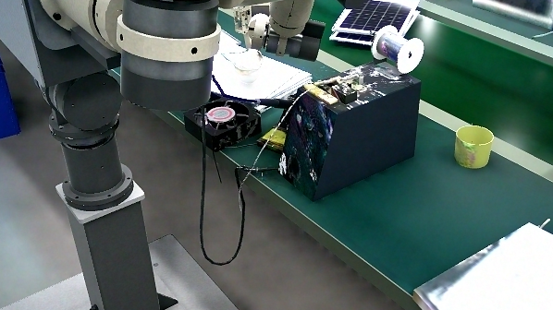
Which has the lower depth value, the spot at pixel <411, 30> or the spot at pixel <357, 258>?
The spot at pixel <357, 258>.
Who's farther from the camera here, the yellowish cup seen at <473, 148> or the spot at pixel <6, 105>?
The spot at pixel <6, 105>.
Work out how far the spot at pixel <12, 176> is from the camera's viewpoint.
2.61 metres.
